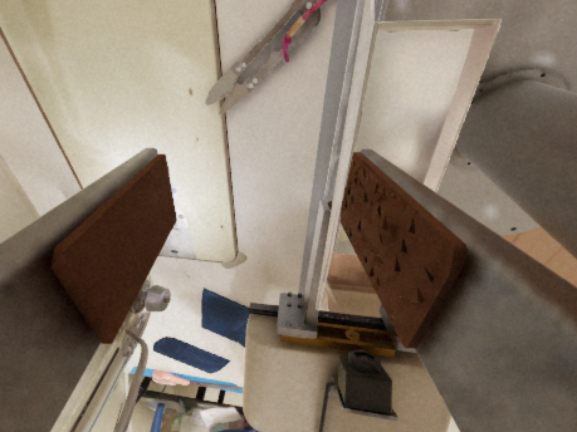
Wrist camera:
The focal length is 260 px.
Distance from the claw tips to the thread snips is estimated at 14.3 cm.
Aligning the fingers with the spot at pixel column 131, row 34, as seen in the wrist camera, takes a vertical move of 5.5 cm up.
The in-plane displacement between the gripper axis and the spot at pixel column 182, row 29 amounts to 5.5 cm to the left and 5.8 cm up.
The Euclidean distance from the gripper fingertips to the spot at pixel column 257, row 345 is 13.7 cm.
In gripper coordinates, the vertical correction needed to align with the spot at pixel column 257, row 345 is 13.4 cm down.
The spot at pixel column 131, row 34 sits 19.3 cm from the camera.
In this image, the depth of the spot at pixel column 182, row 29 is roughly 18.5 cm.
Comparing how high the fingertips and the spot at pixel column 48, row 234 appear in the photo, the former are higher.
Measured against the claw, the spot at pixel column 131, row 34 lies left.
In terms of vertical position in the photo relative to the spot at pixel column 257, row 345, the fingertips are further up.
